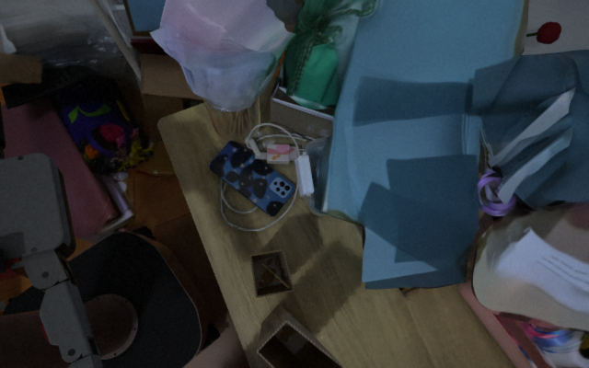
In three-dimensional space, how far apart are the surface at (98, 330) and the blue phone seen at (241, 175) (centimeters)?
Around 57.3 centimeters
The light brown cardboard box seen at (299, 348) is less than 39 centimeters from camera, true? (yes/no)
No
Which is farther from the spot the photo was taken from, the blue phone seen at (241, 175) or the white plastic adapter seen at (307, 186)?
The blue phone
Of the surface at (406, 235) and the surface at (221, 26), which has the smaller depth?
The surface at (221, 26)
